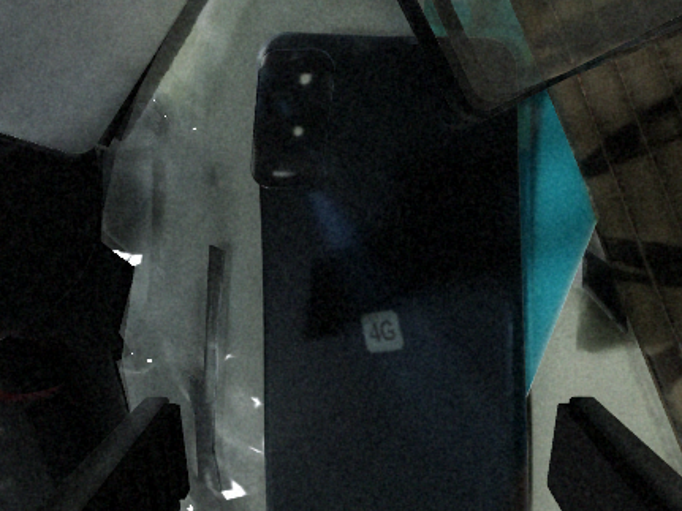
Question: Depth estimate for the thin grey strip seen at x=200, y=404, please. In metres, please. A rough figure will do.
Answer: 0.14 m

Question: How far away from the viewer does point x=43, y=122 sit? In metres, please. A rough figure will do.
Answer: 0.12 m

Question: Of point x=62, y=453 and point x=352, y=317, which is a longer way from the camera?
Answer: Point x=62, y=453

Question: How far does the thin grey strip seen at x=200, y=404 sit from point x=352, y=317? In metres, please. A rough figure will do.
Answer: 0.07 m

